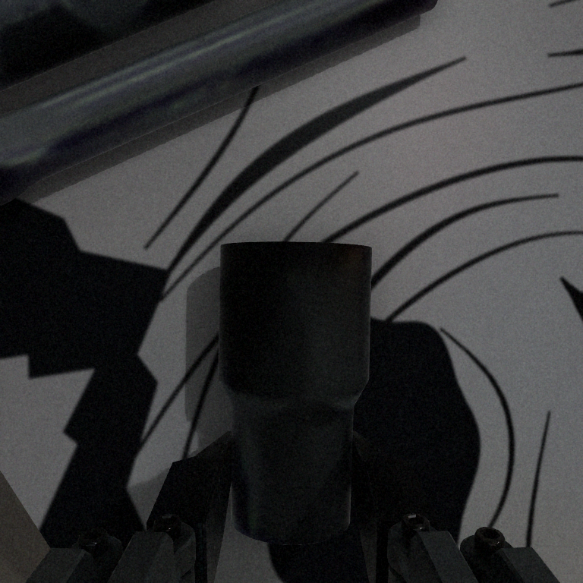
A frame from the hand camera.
Input: What depth does the camera see the spot at pixel 527,482 at? Reply in plain English.
Output: Somewhere near 20.4 cm.
Input: Calculate the distance from the spot at pixel 527,482 to the dark grey pipe reducer located at 305,436. Reply in plain English.
Output: Somewhere around 10.3 cm.
Input: Check the photo: how much farther is the spot at pixel 4,353 than the dark grey pipe reducer located at 305,436? Reply in plain English.
Output: The spot at pixel 4,353 is 2.6 cm farther back.
Input: Need depth of the spot at pixel 263,49 from the camera. Reply in plain English.
Output: I'd say 16.7 cm.
